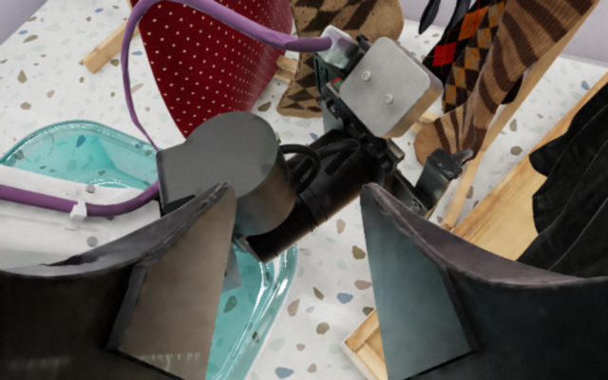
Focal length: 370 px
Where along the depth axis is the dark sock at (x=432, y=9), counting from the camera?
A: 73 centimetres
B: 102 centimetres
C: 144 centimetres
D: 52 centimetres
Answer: D
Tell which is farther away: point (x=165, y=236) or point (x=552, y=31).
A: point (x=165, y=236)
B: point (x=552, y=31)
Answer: B
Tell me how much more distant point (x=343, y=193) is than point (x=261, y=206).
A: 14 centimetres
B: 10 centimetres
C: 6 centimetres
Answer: C
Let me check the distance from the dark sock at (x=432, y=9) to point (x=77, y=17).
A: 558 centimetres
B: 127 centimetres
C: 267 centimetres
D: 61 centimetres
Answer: D
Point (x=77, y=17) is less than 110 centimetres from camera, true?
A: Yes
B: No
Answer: A
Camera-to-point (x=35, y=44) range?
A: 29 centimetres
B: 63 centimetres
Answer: B
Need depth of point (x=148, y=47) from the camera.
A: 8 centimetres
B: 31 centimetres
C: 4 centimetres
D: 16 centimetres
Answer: B
